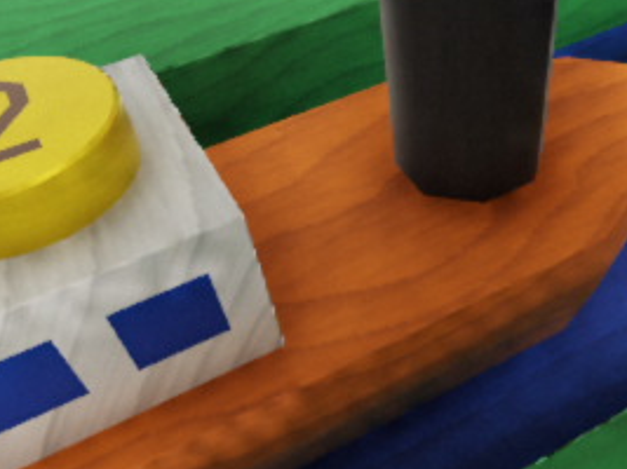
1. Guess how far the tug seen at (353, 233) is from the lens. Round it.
approximately 0.07 m
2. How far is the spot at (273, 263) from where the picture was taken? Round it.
approximately 0.07 m
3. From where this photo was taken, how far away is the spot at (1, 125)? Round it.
approximately 0.06 m
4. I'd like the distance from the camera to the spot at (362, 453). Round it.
approximately 0.07 m
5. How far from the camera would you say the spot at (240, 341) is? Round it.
approximately 0.06 m
